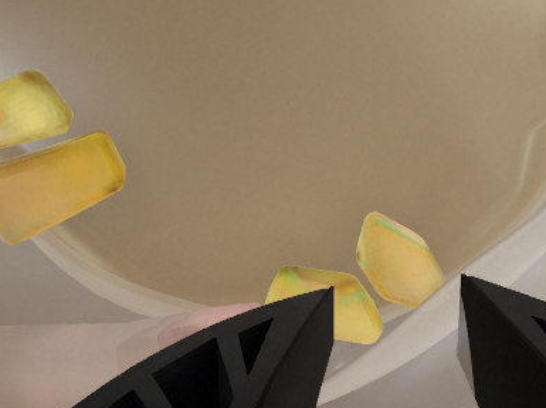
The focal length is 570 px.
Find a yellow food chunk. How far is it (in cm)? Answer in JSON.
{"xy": [416, 265], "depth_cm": 12.7}
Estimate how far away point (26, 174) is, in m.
0.113
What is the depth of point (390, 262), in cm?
12.6
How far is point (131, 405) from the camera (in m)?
0.060
